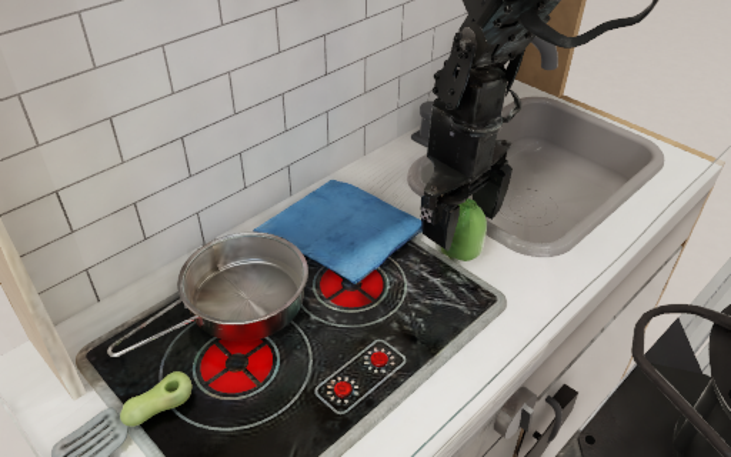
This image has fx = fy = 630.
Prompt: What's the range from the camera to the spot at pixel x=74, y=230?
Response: roughly 18 inches

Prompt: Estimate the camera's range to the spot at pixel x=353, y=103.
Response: roughly 24 inches

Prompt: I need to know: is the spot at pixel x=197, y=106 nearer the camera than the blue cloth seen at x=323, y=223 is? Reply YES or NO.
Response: YES

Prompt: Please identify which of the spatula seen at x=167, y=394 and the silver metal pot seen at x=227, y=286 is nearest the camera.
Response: the spatula

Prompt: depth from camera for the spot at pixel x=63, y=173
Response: roughly 17 inches

